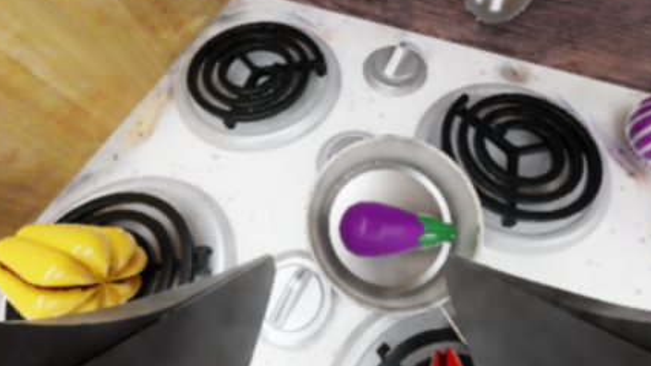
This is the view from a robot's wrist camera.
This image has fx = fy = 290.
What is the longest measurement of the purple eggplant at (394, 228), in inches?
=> 3 inches.
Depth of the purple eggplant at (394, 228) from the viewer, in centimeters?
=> 16 centimeters.
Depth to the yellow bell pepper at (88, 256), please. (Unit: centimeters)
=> 13 centimeters.
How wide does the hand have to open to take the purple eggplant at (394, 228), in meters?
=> 0.03 meters.
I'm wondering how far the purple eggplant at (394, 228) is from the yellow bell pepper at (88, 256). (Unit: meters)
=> 0.14 meters.
